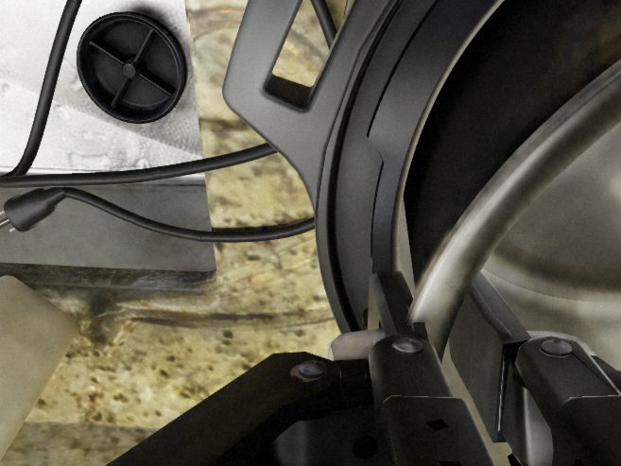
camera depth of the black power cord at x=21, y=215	44.8 centimetres
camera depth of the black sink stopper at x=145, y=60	53.7 centimetres
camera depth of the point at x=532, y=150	11.8 centimetres
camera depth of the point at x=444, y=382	11.5 centimetres
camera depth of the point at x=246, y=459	10.3 centimetres
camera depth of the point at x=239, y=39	17.6 centimetres
